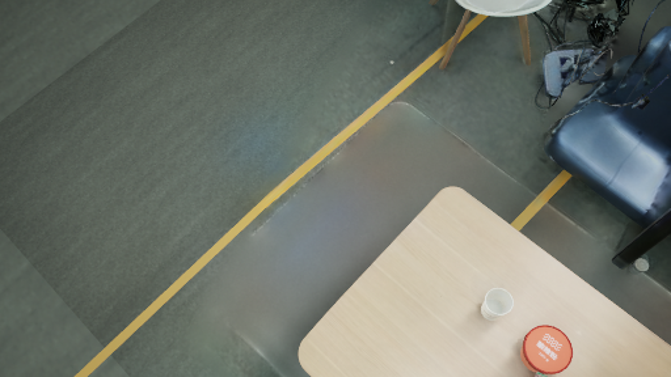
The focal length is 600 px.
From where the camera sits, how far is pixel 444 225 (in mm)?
1734

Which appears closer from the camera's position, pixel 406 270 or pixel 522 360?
pixel 522 360

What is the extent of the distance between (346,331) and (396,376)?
0.174m

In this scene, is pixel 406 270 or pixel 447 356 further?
pixel 406 270

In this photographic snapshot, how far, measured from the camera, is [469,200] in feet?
5.788

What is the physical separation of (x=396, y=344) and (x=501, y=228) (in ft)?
1.496

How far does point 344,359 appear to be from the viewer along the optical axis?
5.207ft

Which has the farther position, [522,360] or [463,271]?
[463,271]

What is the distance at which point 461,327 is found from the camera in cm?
161.0

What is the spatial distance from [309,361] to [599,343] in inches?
30.22

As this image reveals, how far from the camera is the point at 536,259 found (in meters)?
1.681

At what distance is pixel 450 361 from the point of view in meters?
1.574

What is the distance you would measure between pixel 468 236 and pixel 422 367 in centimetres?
39.5

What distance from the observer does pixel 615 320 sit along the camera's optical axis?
1.602m

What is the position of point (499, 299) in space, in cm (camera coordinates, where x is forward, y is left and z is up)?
(160.5, -44.2, -29.8)

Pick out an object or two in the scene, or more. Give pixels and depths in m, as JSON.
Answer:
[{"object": "white cup", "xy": [498, 300], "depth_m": 1.617}]

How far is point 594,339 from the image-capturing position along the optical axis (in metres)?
1.583

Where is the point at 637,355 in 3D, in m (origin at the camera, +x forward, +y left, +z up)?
(1.562, -0.790, -0.437)
